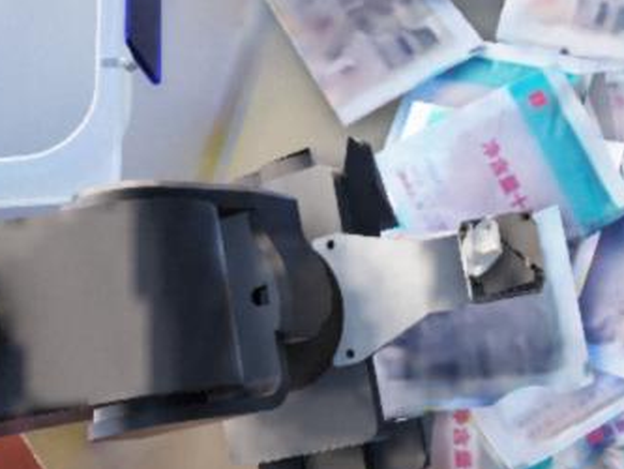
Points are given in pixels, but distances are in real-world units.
Euclidean point (460, 57)–point (416, 419) ... 0.218 m
more remote of point (312, 351) and point (460, 57) ... Point (460, 57)
point (330, 224) distance from lens ... 0.425 m
sensor-to-point (435, 293) distance ... 0.399 m
